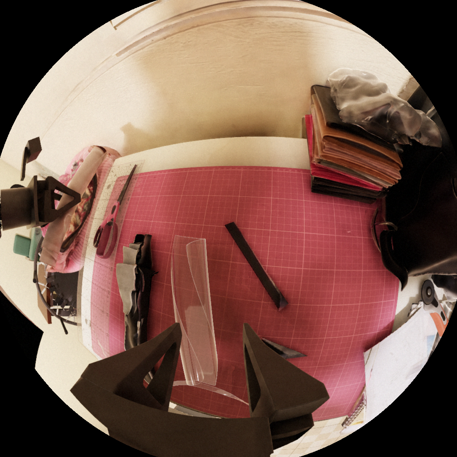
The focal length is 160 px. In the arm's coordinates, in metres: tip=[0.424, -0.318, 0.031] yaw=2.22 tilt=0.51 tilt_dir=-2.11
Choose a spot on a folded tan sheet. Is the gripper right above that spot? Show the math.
Folded tan sheet: at (385, 154)
Going straight down, the gripper lands at: (235, 303)
Offset right in the image ≈ 0.190 m
Offset up in the image ≈ 0.151 m
Image right, in the arm's axes = (cos(yaw), sin(yaw)) = (cos(2.22), sin(2.22)) = (-0.605, 0.797)
Image up, in the arm's axes = (-sin(yaw), cos(yaw)) = (-0.797, -0.605)
Move = offset right * image right + offset up * image up = 0.190 * (-0.605, 0.797) + 0.151 * (-0.797, -0.605) = (-0.235, 0.060) m
Goal = tip + move = (0.424, -0.318) + (-0.235, 0.060) = (0.189, -0.258) m
Length of the move = sqrt((-0.235)^2 + 0.060^2) = 0.243 m
Lined up (within 0.02 m)? 0.243 >= 0.02, so no
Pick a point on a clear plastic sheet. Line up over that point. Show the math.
Clear plastic sheet: at (196, 357)
Going straight down, the gripper lands at: (235, 303)
Offset right in the image ≈ -0.052 m
Offset up in the image ≈ -0.081 m
Image right, in the arm's axes = (cos(yaw), sin(yaw)) = (cos(2.22), sin(2.22)) = (-0.605, 0.797)
Image up, in the arm's axes = (-sin(yaw), cos(yaw)) = (-0.797, -0.605)
Move = offset right * image right + offset up * image up = -0.052 * (-0.605, 0.797) + (-0.081) * (-0.797, -0.605) = (0.096, 0.008) m
Goal = tip + move = (0.424, -0.318) + (0.096, 0.008) = (0.520, -0.310) m
Length of the move = sqrt(0.096^2 + 0.008^2) = 0.096 m
Lined up before moving (within 0.02 m)? 0.096 >= 0.02, so no
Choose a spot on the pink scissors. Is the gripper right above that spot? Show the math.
Pink scissors: at (105, 233)
Going straight down, the gripper lands at: (235, 303)
Offset right in the image ≈ -0.264 m
Offset up in the image ≈ 0.107 m
Image right, in the arm's axes = (cos(yaw), sin(yaw)) = (cos(2.22), sin(2.22)) = (-0.605, 0.797)
Image up, in the arm's axes = (-sin(yaw), cos(yaw)) = (-0.797, -0.605)
Move = offset right * image right + offset up * image up = -0.264 * (-0.605, 0.797) + 0.107 * (-0.797, -0.605) = (0.074, -0.275) m
Goal = tip + move = (0.424, -0.318) + (0.074, -0.275) = (0.498, -0.593) m
Length of the move = sqrt(0.074^2 + (-0.275)^2) = 0.285 m
Lined up (within 0.02 m)? 0.285 >= 0.02, so no
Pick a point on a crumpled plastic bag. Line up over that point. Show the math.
Crumpled plastic bag: at (363, 104)
Going straight down, the gripper lands at: (235, 303)
Offset right in the image ≈ 0.150 m
Offset up in the image ≈ 0.178 m
Image right, in the arm's axes = (cos(yaw), sin(yaw)) = (cos(2.22), sin(2.22)) = (-0.605, 0.797)
Image up, in the arm's axes = (-sin(yaw), cos(yaw)) = (-0.797, -0.605)
Move = offset right * image right + offset up * image up = 0.150 * (-0.605, 0.797) + 0.178 * (-0.797, -0.605) = (-0.233, 0.012) m
Goal = tip + move = (0.424, -0.318) + (-0.233, 0.012) = (0.191, -0.306) m
Length of the move = sqrt((-0.233)^2 + 0.012^2) = 0.233 m
Lined up before moving (within 0.02 m)? 0.233 >= 0.02, so no
